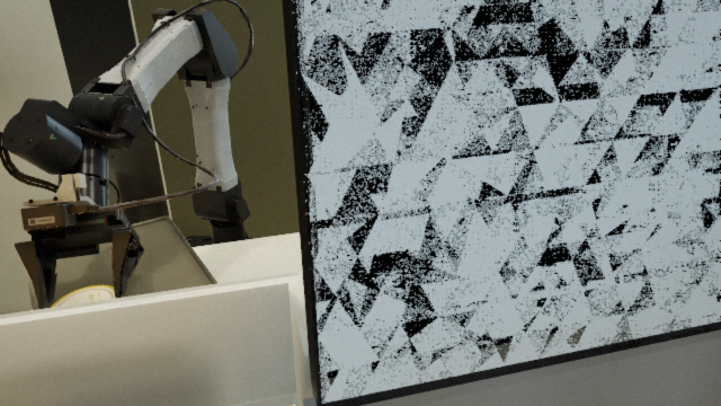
Relative to the camera, the spot at pixel (320, 176) sits at a depth of 0.334 m.
The spot at pixel (337, 350) appears at a camera distance of 0.395 m.
The distance from the camera to the spot at pixel (103, 245) is 0.782 m.
Of the spot at pixel (585, 349) and the spot at pixel (106, 296), the one with the larger depth is the spot at pixel (106, 296).
